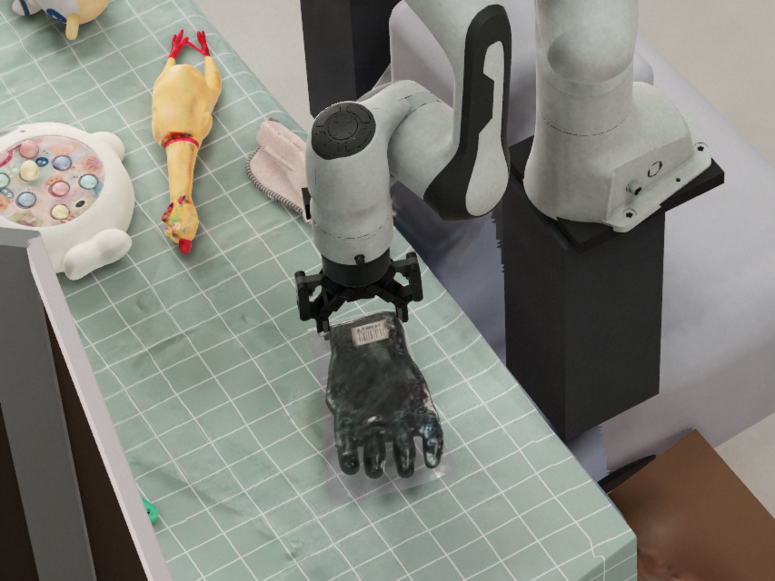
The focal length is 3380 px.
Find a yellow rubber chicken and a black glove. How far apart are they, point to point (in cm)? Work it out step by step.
Yellow rubber chicken: at (191, 109), depth ≈ 399.6 cm
Black glove: at (355, 367), depth ≈ 373.0 cm
Gap across the image ≈ 36.2 cm
Depth gap = 399.6 − 373.0 = 26.6 cm
Straight-line distance = √(gap across the image² + depth gap²) = √(36.2² + 26.6²) = 44.9 cm
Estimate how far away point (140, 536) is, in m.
2.447
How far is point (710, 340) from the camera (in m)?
4.327
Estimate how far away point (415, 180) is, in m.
3.566
